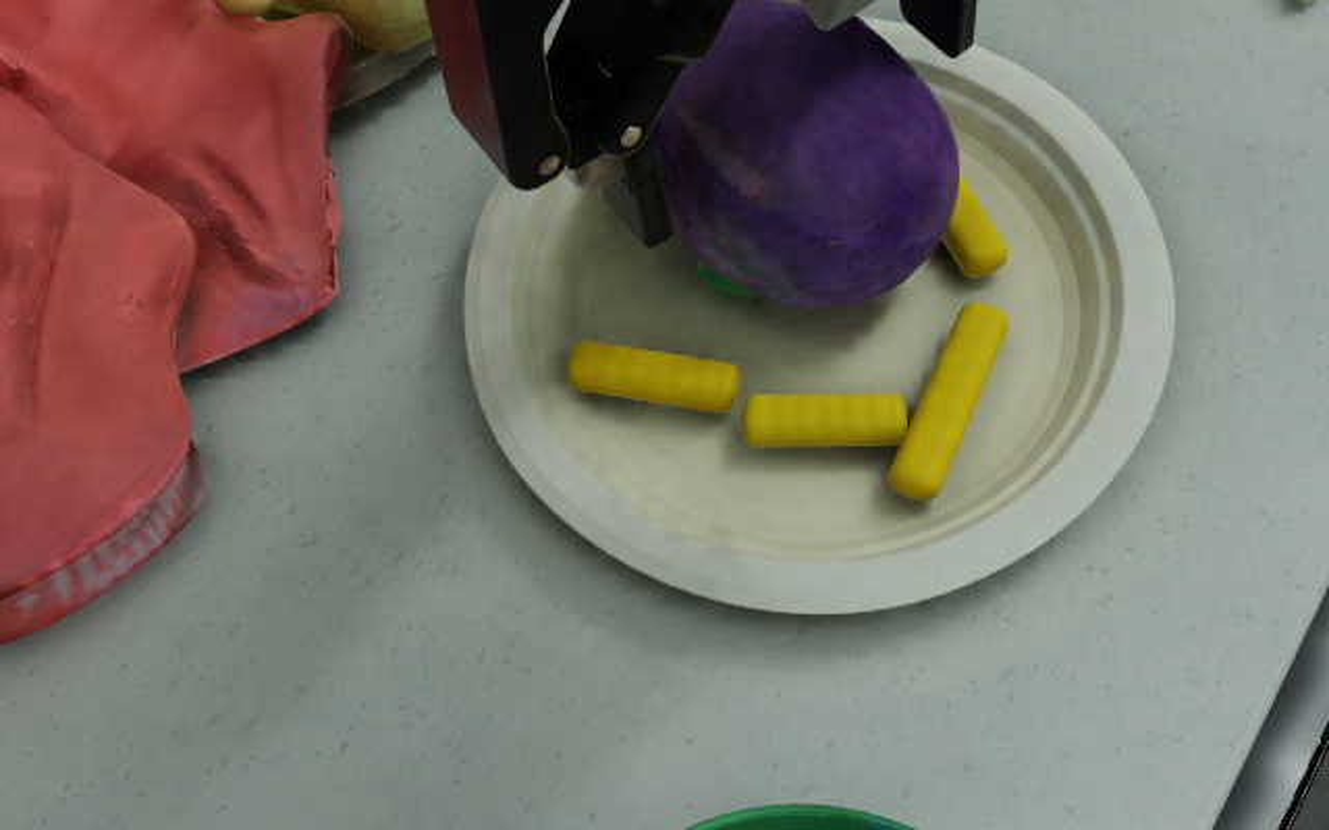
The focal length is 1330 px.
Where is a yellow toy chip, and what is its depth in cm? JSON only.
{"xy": [613, 368], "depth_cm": 32.6}
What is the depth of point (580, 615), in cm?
31.0
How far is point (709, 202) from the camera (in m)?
0.311
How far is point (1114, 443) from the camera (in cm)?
30.5
